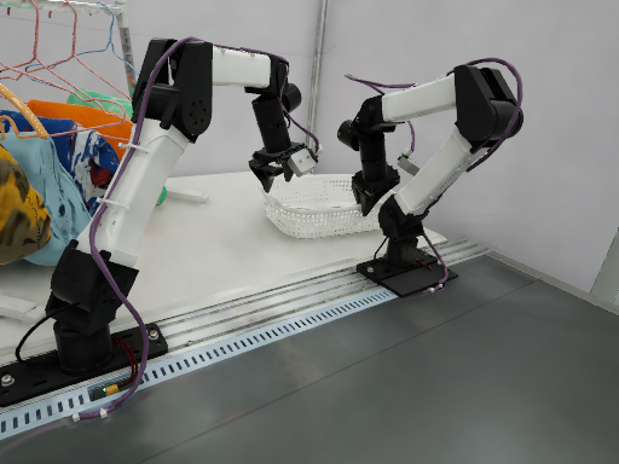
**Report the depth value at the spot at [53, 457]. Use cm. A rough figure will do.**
41

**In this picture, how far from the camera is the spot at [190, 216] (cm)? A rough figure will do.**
104

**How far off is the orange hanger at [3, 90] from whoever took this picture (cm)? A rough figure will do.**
49

